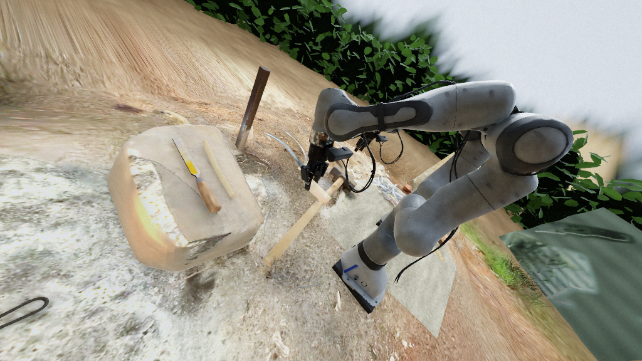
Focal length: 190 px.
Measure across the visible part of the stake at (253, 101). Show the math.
Real size ≈ 40.8 cm
Edge pixels: (238, 149), (265, 67)
Apparent size = sqrt((265 - 238)^2 + (149 - 67)^2) = 86 px
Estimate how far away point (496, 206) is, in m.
0.454
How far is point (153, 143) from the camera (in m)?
0.557
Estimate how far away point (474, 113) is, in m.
0.410
